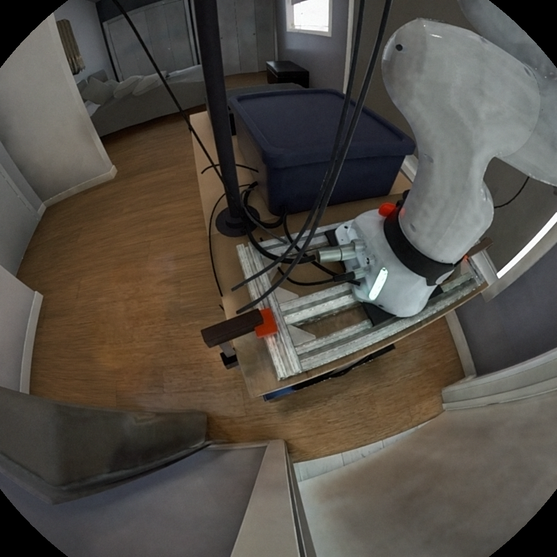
Q: Give an estimate of the distance between the spot at pixel (260,135) and the spot at pixel (94,436). Measure in cm.
A: 63.7 cm
Q: Give an estimate of the distance between the spot at pixel (289,325) and the spot at pixel (338,387). Measure in cm.
A: 81.4 cm
Q: Give an estimate of the distance between the spot at pixel (299,340) and the spot at pixel (313,169). Measure in cm.
A: 32.3 cm
Q: Find the difference in distance from the camera, the spot at pixel (260,135) versus the spot at pixel (416,178). Measure in cm.
A: 19.2 cm
